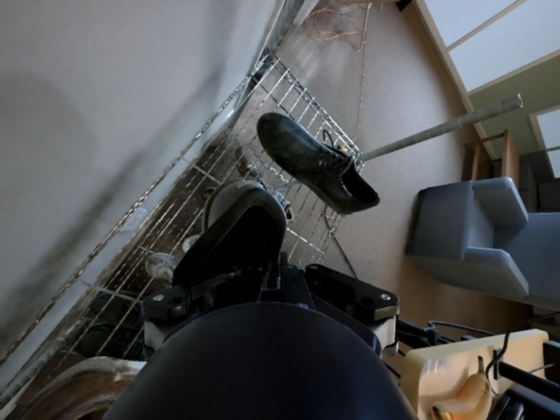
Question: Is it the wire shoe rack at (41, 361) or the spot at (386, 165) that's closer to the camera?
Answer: The wire shoe rack at (41, 361).

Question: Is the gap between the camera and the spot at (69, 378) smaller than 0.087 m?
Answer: No.

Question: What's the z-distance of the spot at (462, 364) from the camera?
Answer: 0.301 m.

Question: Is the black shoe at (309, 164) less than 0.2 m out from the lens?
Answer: No.

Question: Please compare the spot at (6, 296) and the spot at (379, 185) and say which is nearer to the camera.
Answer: The spot at (6, 296).

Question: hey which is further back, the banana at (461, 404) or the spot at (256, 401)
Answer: The banana at (461, 404).

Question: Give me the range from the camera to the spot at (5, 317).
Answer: 0.251 m.

